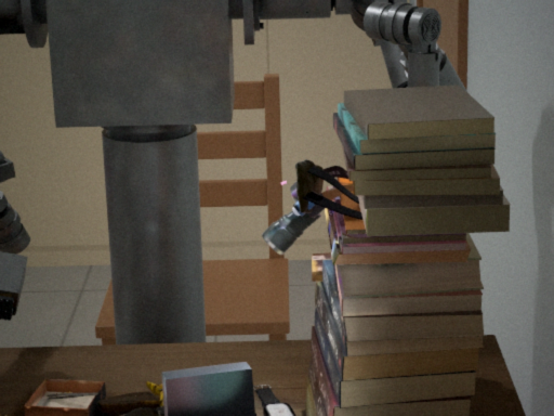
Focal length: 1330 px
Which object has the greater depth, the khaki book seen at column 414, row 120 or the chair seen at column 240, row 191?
The chair

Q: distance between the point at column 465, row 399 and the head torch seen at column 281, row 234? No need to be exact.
Around 1ft

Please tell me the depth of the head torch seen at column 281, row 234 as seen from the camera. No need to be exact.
Around 5ft

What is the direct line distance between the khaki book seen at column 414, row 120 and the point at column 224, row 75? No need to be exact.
Around 2ft

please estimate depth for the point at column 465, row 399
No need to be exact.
Around 5ft

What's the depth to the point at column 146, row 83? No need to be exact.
Around 7ft

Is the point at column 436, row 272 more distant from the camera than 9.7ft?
No

